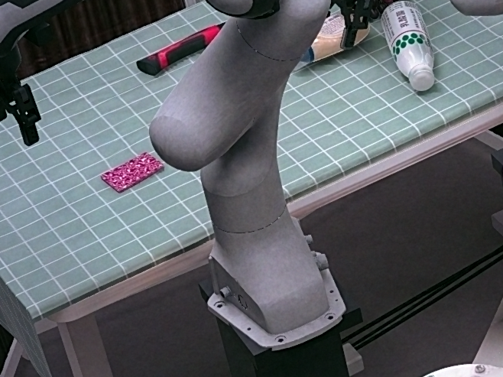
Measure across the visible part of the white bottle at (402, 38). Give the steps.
Physical size ≈ 7.0 cm
Edges: (387, 44), (427, 31)
Size in pixels = √((427 − 387)² + (44 − 31)²) = 42 px
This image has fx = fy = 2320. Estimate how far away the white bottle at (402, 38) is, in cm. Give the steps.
Distance = focal length × physical size ÷ size in pixels = 2320 × 7.0 ÷ 42 = 386.7 cm
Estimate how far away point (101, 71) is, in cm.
398.5
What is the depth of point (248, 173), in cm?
324.6
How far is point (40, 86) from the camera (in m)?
3.974
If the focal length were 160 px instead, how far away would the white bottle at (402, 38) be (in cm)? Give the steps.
Distance = focal length × physical size ÷ size in pixels = 160 × 7.0 ÷ 42 = 26.7 cm
